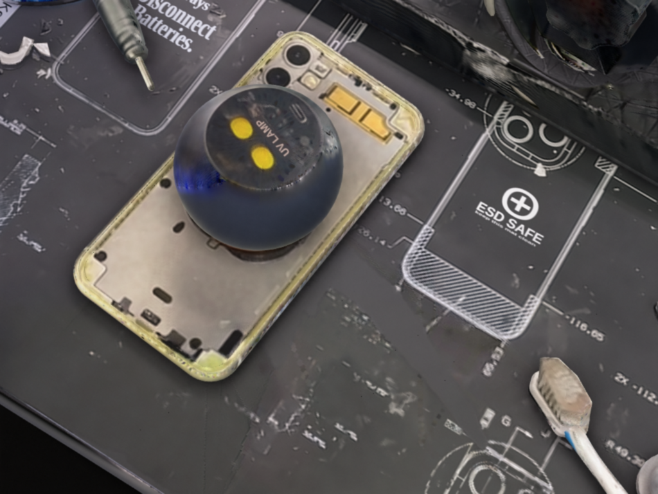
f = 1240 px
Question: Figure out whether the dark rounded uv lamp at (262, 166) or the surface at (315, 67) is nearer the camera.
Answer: the dark rounded uv lamp at (262, 166)

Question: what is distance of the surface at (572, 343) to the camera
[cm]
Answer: 50.1 cm

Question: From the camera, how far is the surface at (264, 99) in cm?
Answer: 45.6 cm

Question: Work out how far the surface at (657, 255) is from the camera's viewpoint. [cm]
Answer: 52.1 cm

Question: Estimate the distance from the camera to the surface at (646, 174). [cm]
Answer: 53.2 cm

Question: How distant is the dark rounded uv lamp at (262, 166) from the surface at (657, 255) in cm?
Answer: 18.2 cm

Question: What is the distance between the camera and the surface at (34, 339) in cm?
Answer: 47.3 cm

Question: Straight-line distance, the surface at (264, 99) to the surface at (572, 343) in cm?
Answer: 16.0 cm

